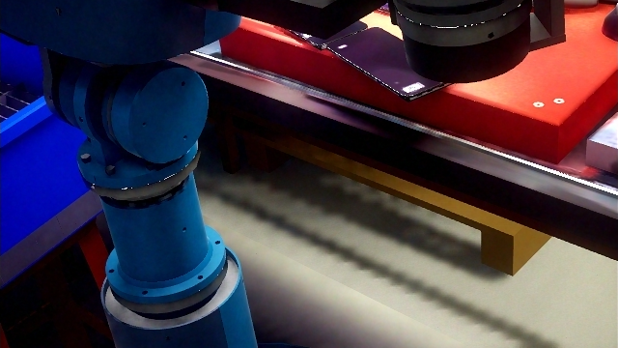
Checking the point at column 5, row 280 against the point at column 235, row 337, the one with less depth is the point at column 235, row 337.
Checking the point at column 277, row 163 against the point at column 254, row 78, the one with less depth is the point at column 254, row 78.
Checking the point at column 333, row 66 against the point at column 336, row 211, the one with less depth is the point at column 333, row 66.
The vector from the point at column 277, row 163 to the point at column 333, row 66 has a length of 1.3 metres.
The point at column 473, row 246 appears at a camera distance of 2.0 metres.
